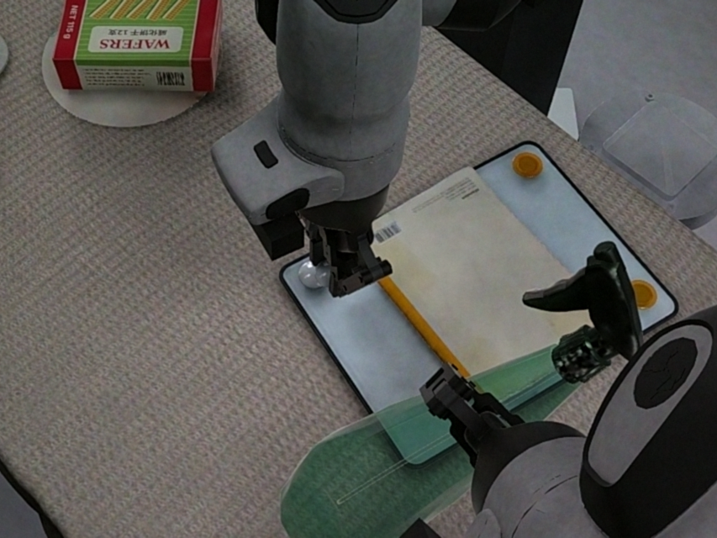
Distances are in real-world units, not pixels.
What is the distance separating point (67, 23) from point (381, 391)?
0.486 meters

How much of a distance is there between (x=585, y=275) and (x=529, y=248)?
358mm

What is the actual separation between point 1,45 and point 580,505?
33.48 inches

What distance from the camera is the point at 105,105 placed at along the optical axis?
99.8 centimetres

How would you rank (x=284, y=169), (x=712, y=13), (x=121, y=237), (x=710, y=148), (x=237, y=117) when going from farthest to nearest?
(x=712, y=13) → (x=710, y=148) → (x=237, y=117) → (x=121, y=237) → (x=284, y=169)

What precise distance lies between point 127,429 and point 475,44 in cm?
64.5

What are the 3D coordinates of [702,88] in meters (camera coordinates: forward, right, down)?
(1.986, 0.686, -0.360)

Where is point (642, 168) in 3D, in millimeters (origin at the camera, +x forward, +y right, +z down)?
(1247, 356, -126)

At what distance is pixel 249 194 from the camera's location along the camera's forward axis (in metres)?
0.641

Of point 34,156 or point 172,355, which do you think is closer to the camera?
point 172,355

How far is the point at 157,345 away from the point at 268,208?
0.284 meters

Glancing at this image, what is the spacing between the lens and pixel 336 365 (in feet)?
2.836

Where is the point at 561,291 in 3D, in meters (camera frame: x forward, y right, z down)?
(0.590, 0.121, 0.013)

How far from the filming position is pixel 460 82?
1.037 metres

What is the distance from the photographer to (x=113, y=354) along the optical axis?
0.869 metres

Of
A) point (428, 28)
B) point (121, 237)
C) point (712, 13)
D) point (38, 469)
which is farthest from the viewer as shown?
point (712, 13)

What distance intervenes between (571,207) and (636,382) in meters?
0.583

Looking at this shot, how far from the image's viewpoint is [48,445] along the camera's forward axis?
0.825m

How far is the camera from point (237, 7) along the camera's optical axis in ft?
3.550

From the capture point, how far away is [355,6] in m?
0.534

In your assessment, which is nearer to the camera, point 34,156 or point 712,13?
point 34,156

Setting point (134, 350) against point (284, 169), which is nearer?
point (284, 169)

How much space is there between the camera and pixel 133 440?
830mm
